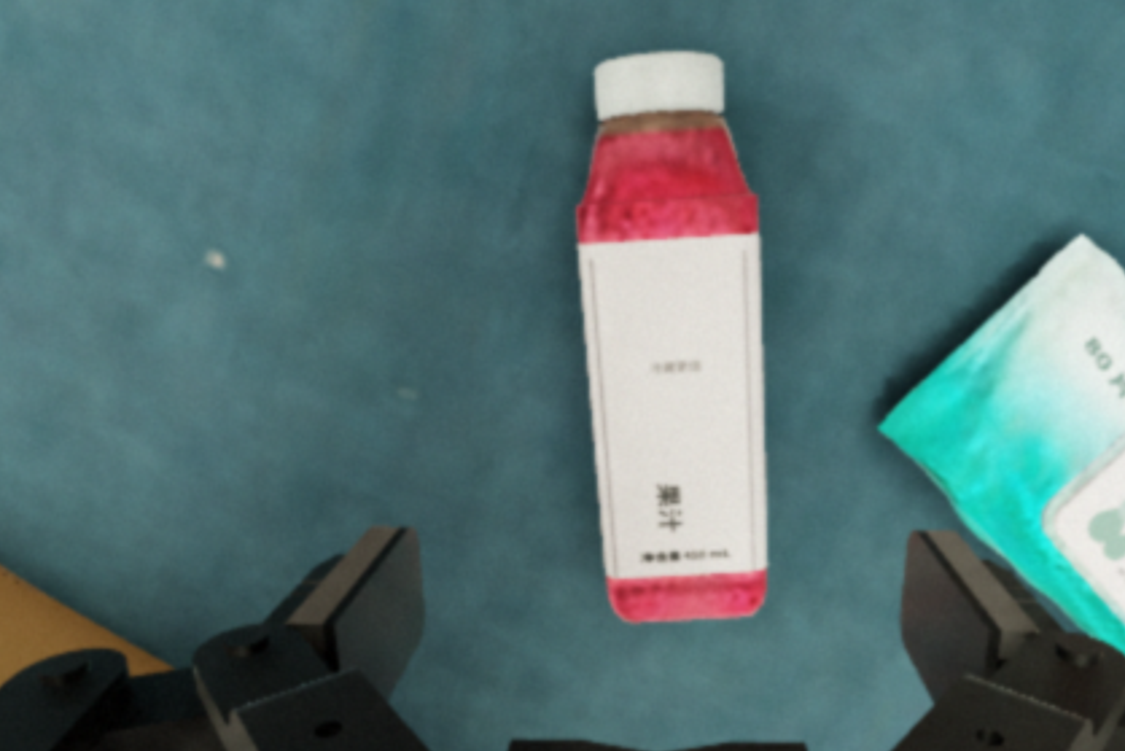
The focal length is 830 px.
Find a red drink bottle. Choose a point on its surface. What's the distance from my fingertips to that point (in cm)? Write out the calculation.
Where the fingertips would meet: pixel (661, 564), depth ≈ 15.3 cm
Red drink bottle: pixel (641, 305), depth ≈ 25.1 cm
Forward = object depth − fingertip depth = 25.1 − 15.3 = 9.8 cm
Right of the fingertips ≈ -0.5 cm
Down from the fingertips ≈ -6.5 cm
Straight-line distance = √(forward² + right² + down²) = √(9.8² + (-0.5)² + (-6.5)²) = 11.8 cm
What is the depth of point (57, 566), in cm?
34.1
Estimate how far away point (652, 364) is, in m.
0.257
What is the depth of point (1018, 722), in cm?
7.9
